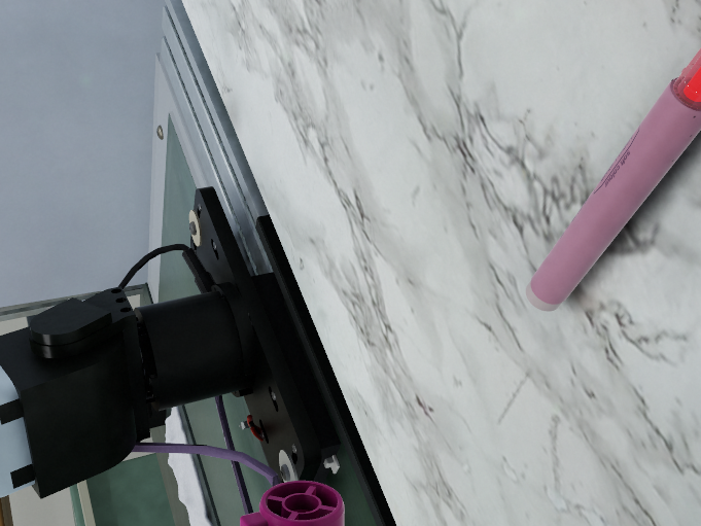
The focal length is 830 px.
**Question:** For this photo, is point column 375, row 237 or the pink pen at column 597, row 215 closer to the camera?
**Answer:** pink pen at column 597, row 215

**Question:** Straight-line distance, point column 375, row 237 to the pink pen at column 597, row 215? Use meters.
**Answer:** 0.154

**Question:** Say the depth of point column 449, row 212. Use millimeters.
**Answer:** 288

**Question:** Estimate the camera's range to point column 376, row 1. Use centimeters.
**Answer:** 30.8

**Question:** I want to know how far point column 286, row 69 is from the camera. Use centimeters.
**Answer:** 40.7

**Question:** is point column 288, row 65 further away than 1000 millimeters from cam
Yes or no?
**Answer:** no

